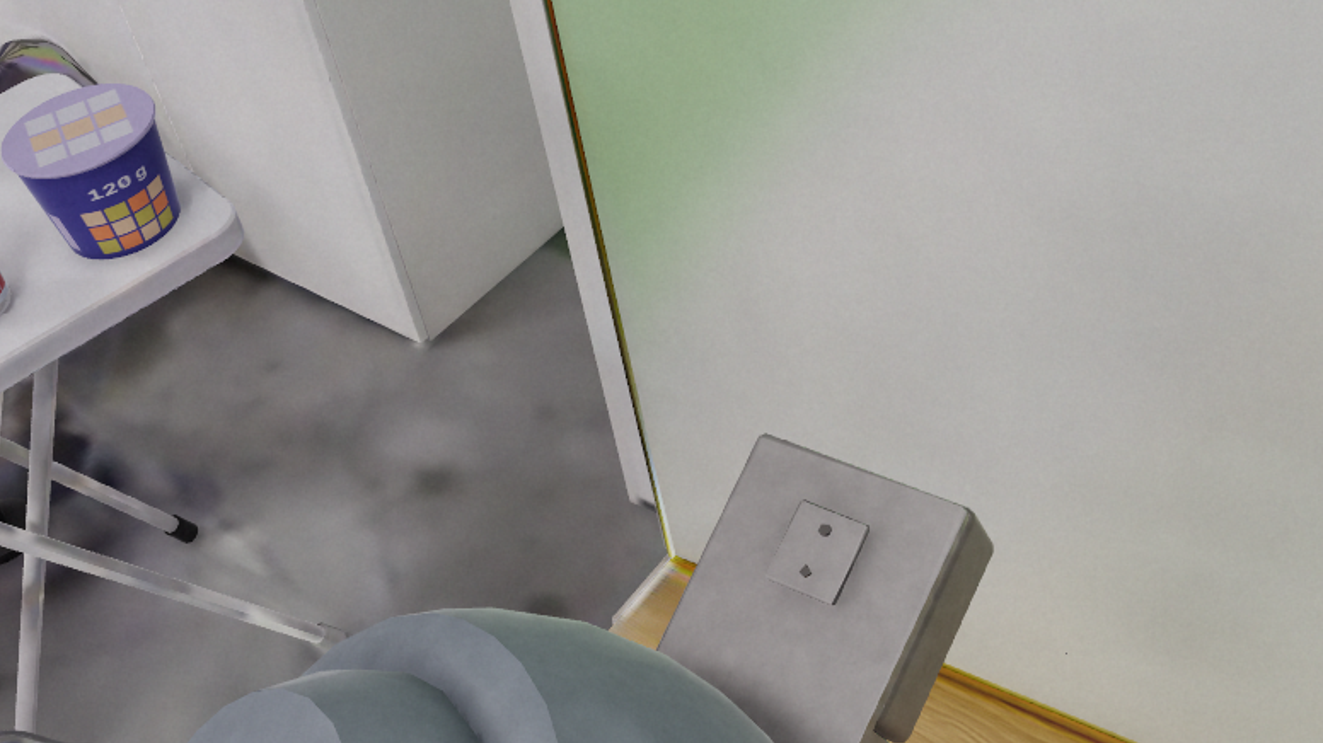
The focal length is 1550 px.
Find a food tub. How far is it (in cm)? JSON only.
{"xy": [89, 137], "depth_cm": 133.6}
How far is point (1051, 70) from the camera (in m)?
0.608
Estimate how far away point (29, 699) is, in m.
1.750
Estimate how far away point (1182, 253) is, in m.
0.631
